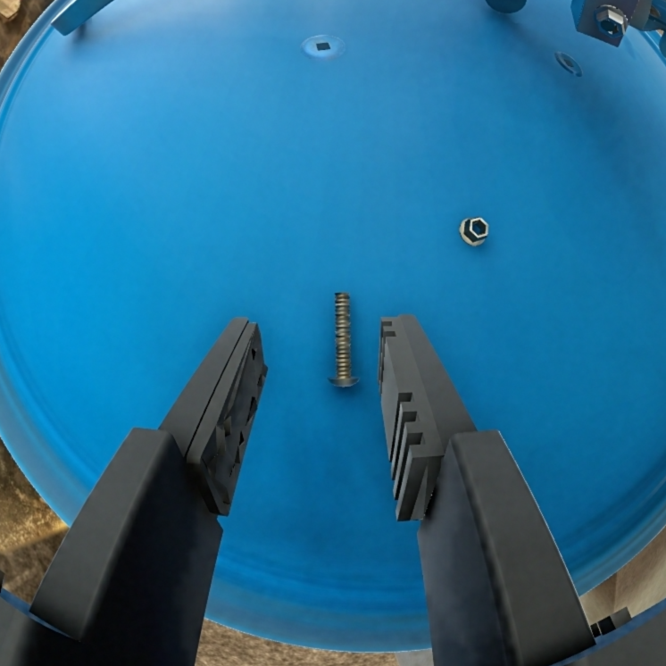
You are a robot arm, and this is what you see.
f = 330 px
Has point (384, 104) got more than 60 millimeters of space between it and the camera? Yes.
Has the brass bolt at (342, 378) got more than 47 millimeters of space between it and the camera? Yes.
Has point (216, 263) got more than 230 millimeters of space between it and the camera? No.
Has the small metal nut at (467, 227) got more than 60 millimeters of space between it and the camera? Yes.
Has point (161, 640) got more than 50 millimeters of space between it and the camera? No.
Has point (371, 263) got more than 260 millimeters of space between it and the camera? No.
